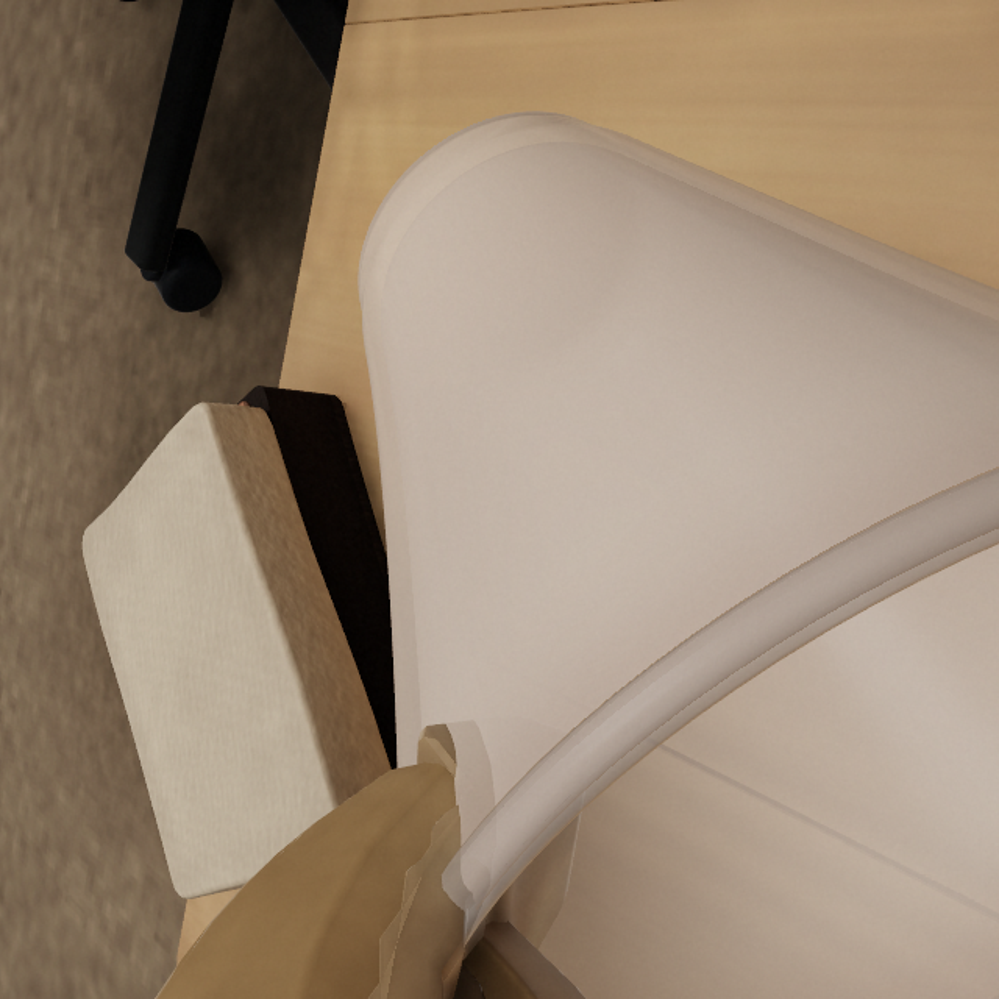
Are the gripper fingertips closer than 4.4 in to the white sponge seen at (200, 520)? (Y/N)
N
